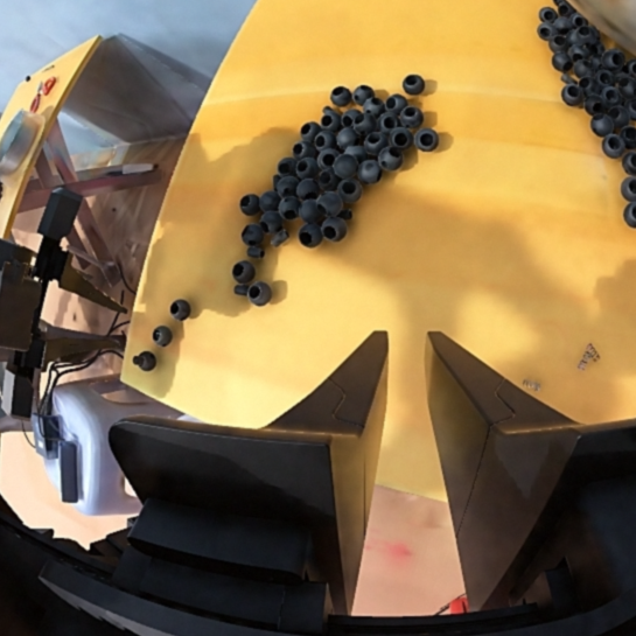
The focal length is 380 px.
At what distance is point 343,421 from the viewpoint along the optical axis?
0.197 ft

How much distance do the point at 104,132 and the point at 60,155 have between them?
0.47 metres

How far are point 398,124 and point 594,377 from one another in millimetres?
218

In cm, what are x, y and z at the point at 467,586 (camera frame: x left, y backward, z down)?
(-3.0, -6.2, 5.8)

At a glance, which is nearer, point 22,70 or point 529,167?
point 529,167

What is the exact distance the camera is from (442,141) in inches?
9.50

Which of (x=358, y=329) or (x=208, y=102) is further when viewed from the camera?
(x=208, y=102)

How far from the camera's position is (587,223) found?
0.640 ft

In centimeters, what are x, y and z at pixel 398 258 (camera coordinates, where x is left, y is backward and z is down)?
(-5.3, -24.4, -3.9)

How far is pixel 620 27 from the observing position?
13.1 centimetres

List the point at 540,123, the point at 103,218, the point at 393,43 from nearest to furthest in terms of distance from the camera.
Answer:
the point at 540,123 < the point at 393,43 < the point at 103,218

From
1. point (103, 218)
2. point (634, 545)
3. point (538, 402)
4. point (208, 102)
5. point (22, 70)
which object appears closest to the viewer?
point (634, 545)

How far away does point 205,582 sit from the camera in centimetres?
3.9

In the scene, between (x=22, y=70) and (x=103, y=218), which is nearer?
(x=22, y=70)

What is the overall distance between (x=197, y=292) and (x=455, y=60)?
0.29m

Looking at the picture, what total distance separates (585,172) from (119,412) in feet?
2.80

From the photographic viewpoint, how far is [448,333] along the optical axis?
0.23 meters

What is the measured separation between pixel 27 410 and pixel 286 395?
216 mm

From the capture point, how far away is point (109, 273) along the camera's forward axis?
3.437 ft

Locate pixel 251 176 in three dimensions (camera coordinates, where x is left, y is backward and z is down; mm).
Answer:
(59, -303, -119)

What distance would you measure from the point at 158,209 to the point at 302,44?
89.9 centimetres

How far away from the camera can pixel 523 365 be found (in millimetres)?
204

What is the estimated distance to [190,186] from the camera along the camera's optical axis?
0.33 meters
